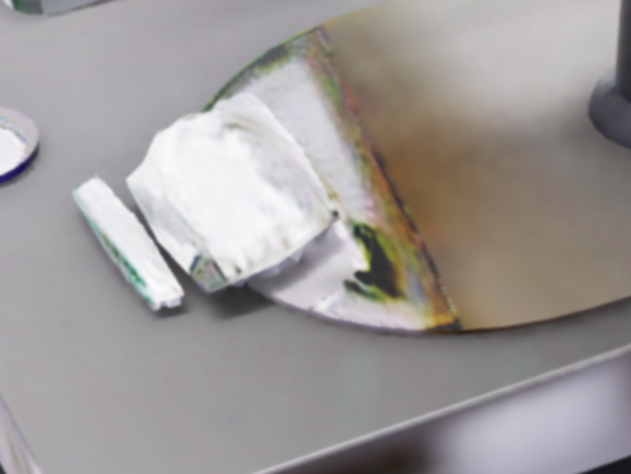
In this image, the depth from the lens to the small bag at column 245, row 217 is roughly 24.9 in.
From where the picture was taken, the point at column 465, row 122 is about 26.0 in away.
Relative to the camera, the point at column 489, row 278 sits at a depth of 24.5 in.
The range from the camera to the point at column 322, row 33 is 27.3 in.
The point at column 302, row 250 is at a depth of 24.7 in.
